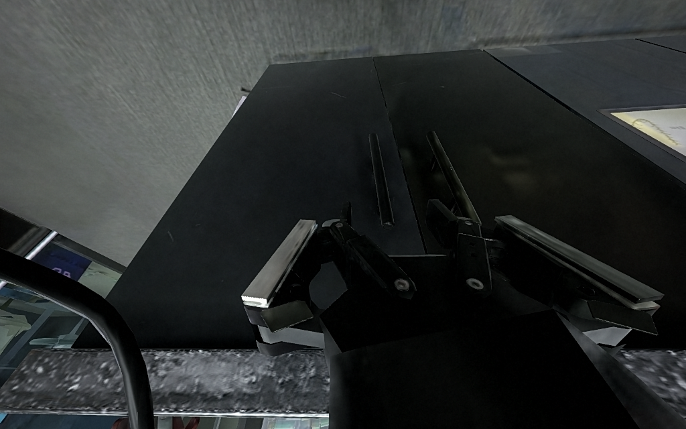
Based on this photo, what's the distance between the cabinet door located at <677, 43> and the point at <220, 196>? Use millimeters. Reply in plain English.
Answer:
Straight-line distance, the cabinet door located at <677, 43> to the point at <220, 196>: 1123 mm.
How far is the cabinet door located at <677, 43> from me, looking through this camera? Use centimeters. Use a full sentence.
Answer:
The depth of the cabinet door located at <677, 43> is 53.0 cm.
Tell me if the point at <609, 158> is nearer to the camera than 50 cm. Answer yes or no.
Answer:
Yes.
